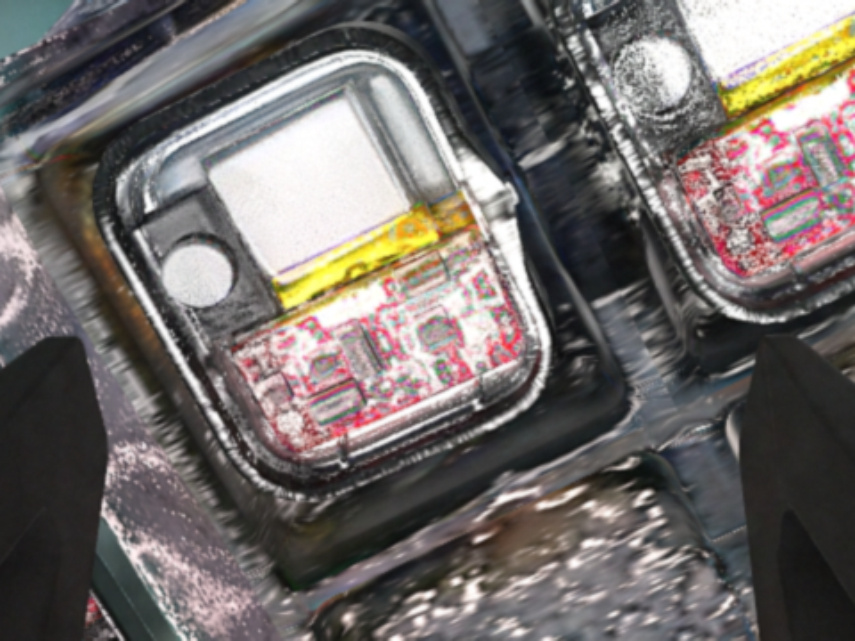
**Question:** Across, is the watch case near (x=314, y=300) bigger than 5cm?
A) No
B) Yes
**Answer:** A)

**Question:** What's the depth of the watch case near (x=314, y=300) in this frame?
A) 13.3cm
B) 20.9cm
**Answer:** A)

